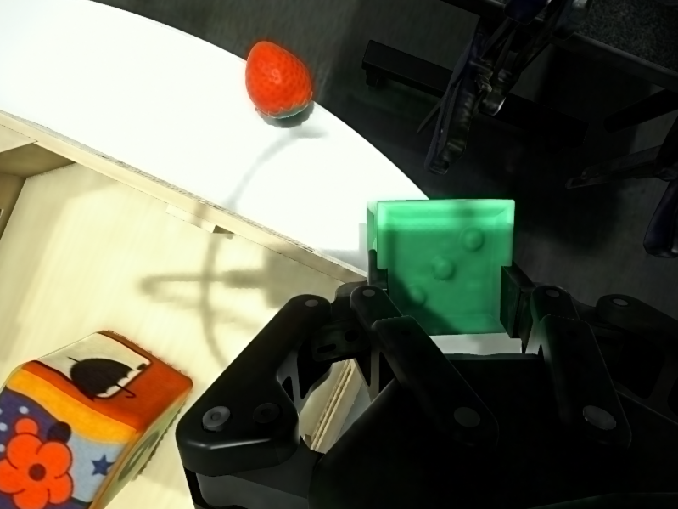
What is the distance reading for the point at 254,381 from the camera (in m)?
0.086

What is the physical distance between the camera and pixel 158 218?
0.925 ft

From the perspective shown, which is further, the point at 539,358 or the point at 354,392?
the point at 354,392

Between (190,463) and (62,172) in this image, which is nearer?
(190,463)

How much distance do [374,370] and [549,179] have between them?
1.102 m

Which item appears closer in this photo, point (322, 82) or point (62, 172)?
point (62, 172)

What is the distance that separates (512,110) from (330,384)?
864 mm

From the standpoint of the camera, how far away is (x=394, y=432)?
0.243 ft

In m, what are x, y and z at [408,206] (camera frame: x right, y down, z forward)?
(0.027, -0.018, 0.139)

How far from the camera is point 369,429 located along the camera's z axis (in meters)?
0.075

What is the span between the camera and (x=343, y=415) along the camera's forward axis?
9.39 inches

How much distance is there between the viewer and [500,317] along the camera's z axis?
0.146m

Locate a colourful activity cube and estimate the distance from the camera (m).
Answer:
(91, 437), 0.209 m

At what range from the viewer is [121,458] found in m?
0.212

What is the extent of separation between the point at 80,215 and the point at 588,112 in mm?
1195

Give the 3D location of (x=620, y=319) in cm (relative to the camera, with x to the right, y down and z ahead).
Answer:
(8.4, 1.9, 10.5)

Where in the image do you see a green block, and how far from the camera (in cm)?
[428,262], 14.5 cm

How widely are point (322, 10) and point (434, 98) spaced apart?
1.236 ft

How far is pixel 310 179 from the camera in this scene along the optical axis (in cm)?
28.4
